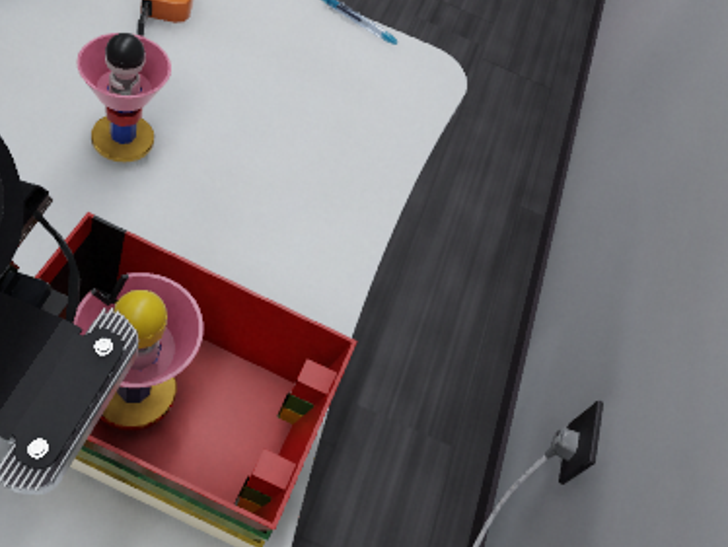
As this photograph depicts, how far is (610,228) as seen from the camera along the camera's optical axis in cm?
123.2

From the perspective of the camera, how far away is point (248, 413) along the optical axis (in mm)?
526

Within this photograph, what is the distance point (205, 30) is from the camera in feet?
2.49

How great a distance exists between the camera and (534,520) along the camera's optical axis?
1.06 meters

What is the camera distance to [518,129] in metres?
1.77

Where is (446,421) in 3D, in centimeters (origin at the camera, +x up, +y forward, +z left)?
(-24.6, 135.6, -14.1)

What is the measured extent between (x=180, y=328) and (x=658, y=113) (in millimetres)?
1001

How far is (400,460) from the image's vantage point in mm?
1300

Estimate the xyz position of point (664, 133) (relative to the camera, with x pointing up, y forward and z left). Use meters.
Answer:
(0.215, 1.161, -0.457)

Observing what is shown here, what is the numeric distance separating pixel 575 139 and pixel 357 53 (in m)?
1.04

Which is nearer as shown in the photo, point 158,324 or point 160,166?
point 158,324

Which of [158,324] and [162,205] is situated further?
[162,205]

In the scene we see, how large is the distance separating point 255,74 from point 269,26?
2.91 inches

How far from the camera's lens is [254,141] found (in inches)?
27.73

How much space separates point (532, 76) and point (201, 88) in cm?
133.3

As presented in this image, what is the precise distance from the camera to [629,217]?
1.17m
